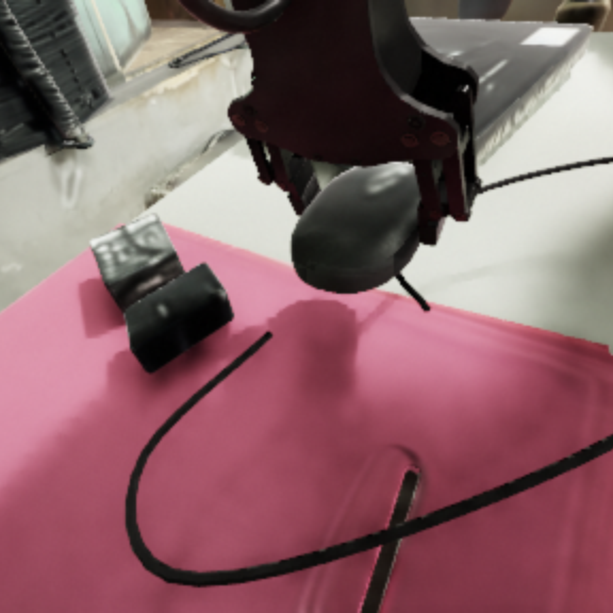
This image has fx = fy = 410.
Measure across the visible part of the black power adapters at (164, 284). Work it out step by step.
Real span ≈ 6.6 cm
Endpoints: (119, 307), (206, 264)
Apparent span = √((206 - 119)² + (307 - 264)²) = 97 px
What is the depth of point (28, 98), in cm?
83.4
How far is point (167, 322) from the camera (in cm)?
22.9
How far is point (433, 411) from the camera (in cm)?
20.8
